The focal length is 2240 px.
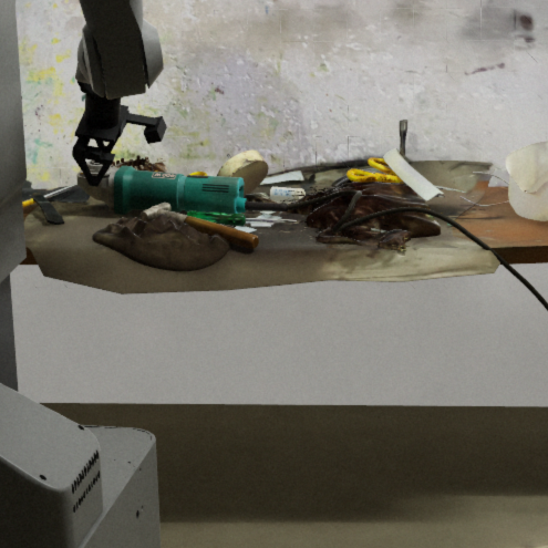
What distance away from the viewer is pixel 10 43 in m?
3.247

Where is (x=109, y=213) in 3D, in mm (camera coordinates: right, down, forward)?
(-291, -107, 3953)

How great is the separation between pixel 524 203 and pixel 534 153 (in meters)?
0.163

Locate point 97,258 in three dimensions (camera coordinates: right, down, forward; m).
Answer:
(-0.294, -0.026, 3.739)

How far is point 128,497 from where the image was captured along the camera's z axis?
11.100ft

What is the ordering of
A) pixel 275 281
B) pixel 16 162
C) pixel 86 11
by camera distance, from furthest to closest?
1. pixel 275 281
2. pixel 16 162
3. pixel 86 11

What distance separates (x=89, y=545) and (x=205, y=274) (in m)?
0.655

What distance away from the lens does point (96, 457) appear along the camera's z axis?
324.0 centimetres

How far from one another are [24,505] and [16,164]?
52.2 cm

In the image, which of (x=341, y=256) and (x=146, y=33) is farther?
(x=341, y=256)

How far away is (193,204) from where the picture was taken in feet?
12.767

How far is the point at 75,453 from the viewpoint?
3.193 metres

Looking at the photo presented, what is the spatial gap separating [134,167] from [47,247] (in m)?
0.324

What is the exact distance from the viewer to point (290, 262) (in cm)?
370.1

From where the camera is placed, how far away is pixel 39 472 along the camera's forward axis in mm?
3099

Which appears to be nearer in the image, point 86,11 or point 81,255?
point 86,11

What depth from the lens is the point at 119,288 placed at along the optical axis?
12.086 ft
